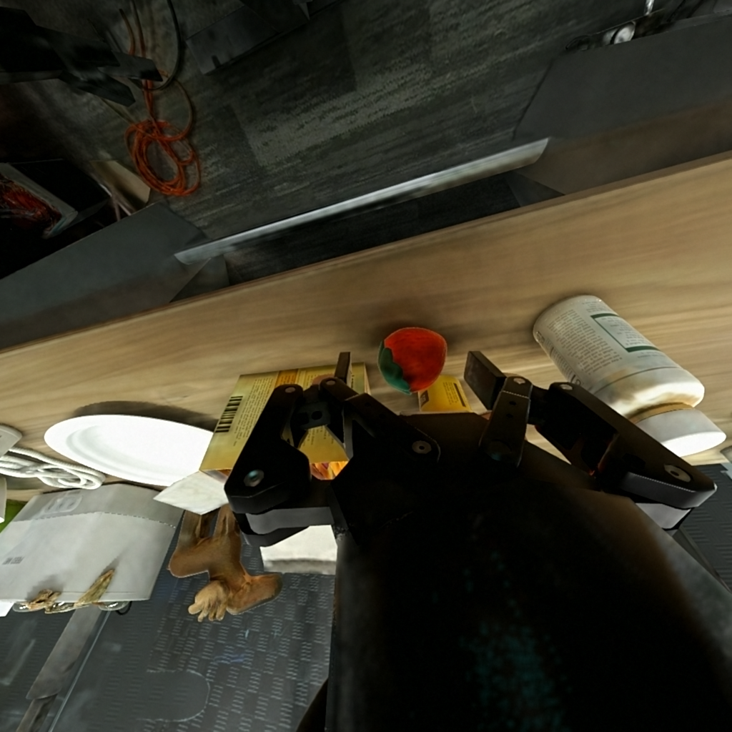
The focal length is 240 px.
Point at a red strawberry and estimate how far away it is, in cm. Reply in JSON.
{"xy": [409, 359], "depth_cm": 14.7}
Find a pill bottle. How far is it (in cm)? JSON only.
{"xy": [577, 350], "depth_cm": 14.0}
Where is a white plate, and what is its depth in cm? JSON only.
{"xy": [114, 442], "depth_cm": 30.2}
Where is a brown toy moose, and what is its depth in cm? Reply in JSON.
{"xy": [233, 581], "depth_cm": 37.0}
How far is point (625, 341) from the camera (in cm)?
12.7
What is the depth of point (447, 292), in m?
0.16
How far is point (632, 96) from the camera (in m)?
0.52
